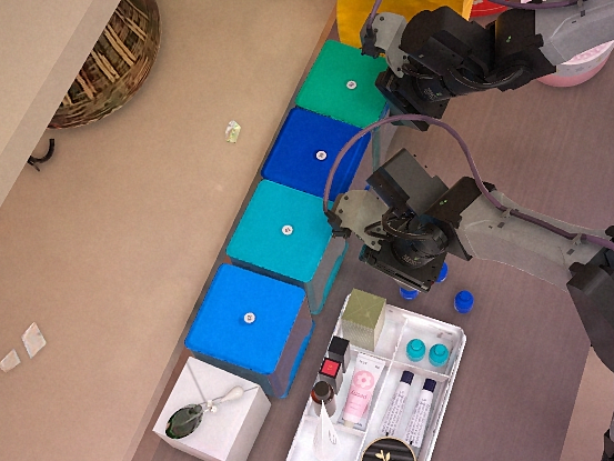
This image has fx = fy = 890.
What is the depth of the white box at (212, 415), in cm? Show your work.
Actual size ≈ 11.9 cm
Opposite edges: (194, 456), (231, 373)
Size in the image = √((231 - 194)² + (456 - 373)²) = 91 px
Depth = focal length · actual size / size in the image = 890 · 11.9 / 91 = 116.4 cm
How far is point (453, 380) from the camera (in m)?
1.20
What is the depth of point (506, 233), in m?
0.89
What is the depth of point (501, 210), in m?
0.91
